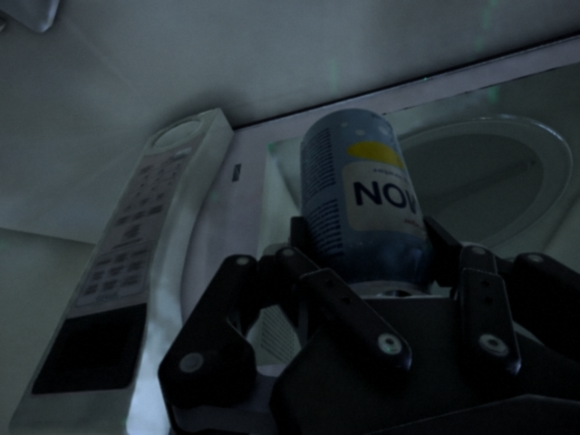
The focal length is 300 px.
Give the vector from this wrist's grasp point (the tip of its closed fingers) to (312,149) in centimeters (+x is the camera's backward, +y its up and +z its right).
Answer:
(-0.5, 4.6, -2.5)

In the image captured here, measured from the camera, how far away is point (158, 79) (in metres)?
0.321

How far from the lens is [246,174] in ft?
0.985

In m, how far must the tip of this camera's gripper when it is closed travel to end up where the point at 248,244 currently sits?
0.102

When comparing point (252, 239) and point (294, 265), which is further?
point (252, 239)

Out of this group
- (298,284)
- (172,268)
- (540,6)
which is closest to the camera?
(298,284)

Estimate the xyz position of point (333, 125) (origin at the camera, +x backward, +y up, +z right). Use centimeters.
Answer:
(-17.6, 5.4, 2.5)

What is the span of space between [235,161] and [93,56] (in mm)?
176

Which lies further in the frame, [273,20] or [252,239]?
[273,20]

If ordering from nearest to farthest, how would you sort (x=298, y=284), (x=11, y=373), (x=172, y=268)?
(x=298, y=284) < (x=172, y=268) < (x=11, y=373)

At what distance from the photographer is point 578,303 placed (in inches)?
3.80

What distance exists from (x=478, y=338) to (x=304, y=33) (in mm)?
297

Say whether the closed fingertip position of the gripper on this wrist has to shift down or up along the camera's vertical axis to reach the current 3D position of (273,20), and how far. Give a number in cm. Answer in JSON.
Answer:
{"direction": "up", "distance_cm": 18.9}

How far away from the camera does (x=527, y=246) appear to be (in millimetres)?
467

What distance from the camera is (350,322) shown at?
0.265 feet

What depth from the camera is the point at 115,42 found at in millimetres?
293

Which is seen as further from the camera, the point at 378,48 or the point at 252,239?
the point at 378,48

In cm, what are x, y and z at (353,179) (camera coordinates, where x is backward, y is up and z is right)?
(-14.6, 1.8, 3.1)

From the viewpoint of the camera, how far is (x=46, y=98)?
0.339 metres

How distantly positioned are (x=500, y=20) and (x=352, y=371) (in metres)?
0.349

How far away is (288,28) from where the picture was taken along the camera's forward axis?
282mm

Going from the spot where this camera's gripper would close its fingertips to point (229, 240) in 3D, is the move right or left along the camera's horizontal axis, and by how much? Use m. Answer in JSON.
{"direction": "left", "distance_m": 0.090}

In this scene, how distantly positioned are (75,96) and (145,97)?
0.258 ft

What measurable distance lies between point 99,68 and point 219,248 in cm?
23.9

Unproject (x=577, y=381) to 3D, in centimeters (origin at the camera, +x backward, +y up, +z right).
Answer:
(-7.1, -3.9, 6.8)

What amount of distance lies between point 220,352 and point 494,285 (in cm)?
8.5

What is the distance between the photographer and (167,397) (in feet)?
0.237
